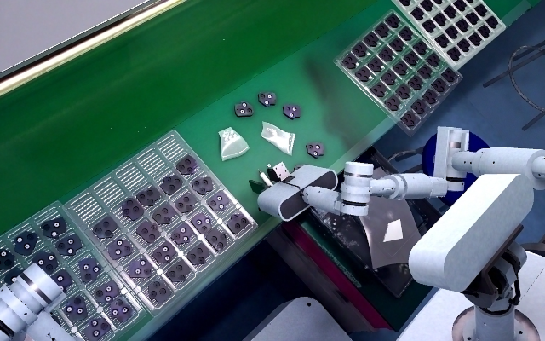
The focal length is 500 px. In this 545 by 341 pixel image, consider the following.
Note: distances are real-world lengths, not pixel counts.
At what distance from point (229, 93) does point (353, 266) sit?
58.4 cm

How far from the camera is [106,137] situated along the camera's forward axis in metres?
1.137

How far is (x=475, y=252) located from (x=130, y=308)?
0.759 m

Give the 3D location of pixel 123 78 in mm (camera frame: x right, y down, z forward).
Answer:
(-360, -222, 1199)

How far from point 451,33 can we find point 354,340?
1172mm

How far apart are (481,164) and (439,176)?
0.413 ft

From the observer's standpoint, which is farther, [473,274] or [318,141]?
[318,141]

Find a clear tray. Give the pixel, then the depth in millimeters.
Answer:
[147,168], 1136 millimeters

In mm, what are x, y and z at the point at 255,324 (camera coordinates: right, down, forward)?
(-61, 568, 1840)

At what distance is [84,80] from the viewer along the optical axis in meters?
1.169

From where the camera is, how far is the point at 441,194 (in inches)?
42.54

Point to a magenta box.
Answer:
[339, 283]

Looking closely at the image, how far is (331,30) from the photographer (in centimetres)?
143.9

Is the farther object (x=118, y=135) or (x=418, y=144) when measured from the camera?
(x=418, y=144)

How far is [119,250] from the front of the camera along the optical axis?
3.447 feet

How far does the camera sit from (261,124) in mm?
1262

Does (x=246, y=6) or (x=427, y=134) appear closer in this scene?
(x=246, y=6)

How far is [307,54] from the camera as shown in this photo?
1.384 metres

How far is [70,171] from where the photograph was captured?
1.086 m
